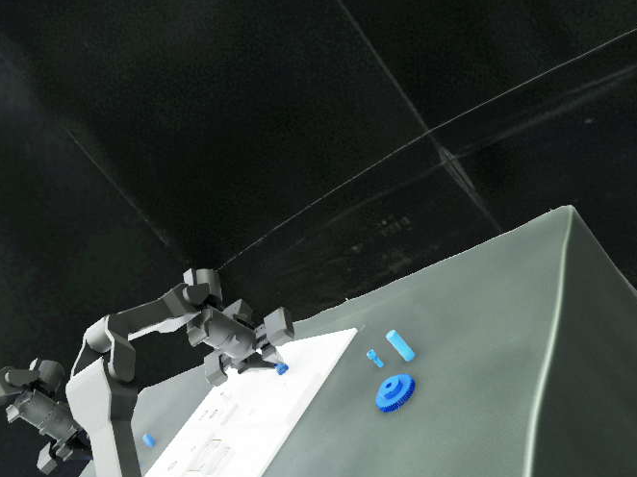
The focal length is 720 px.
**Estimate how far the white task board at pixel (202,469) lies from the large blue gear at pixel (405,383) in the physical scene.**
The Euclidean distance from the large blue gear at pixel (405,383) to the white task board at pixel (202,469) measures 0.402 m.

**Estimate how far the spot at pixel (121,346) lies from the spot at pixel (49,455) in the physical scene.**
The Euclidean distance from the spot at pixel (49,455) to the spot at pixel (121,346) measures 0.642 m.

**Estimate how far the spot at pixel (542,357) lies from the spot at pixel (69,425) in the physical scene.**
The Euclidean distance from the spot at pixel (69,425) to the spot at pixel (542,357) measures 0.972 m.

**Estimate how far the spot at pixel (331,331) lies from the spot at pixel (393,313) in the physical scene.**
The Euclidean distance from the spot at pixel (393,313) to the spot at pixel (331,331) measures 0.161 m.

